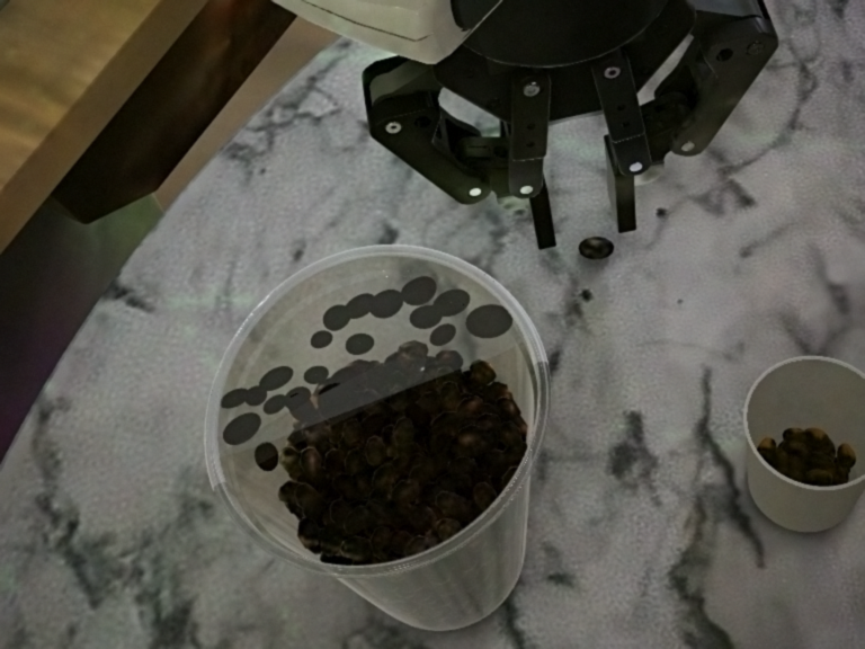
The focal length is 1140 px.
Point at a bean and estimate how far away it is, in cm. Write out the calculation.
Pixel: (594, 245)
Opposite edges: (578, 247), (613, 247)
Apparent span = 613 - 578 = 35 px
Physical span ≈ 1.4 cm
Depth = focal length * physical span / apparent span = 1140 * 1.4 / 35 = 45.6 cm
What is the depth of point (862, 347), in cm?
43.1
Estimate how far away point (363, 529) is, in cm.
33.4
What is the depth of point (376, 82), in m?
0.377
